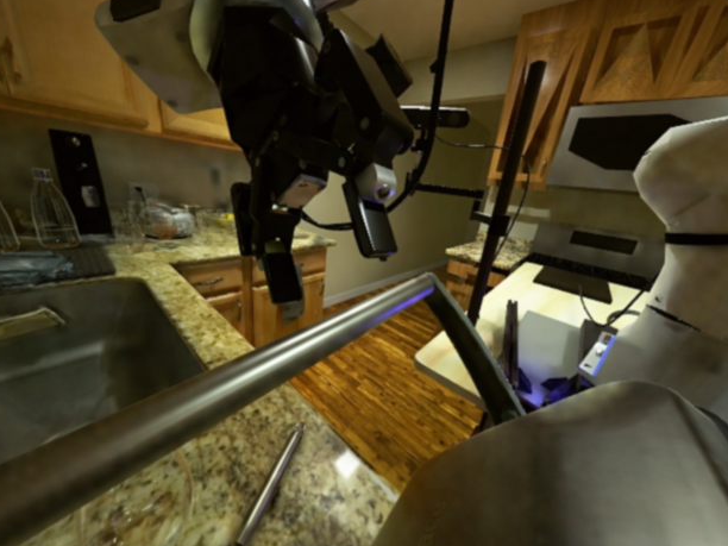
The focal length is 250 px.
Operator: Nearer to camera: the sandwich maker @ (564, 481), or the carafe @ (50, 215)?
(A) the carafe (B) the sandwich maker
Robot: B
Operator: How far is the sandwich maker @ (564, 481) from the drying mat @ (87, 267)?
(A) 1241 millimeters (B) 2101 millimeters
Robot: A
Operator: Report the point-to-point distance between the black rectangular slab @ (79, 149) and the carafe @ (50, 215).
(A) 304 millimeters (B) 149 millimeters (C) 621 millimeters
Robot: A
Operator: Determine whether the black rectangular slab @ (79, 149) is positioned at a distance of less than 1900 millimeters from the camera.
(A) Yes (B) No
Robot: A
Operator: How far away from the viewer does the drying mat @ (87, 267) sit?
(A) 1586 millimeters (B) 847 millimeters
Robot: B
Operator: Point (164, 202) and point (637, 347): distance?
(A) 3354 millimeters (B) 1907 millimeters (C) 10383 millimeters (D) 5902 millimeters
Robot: B
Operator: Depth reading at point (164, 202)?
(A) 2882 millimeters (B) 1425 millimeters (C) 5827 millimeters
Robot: B
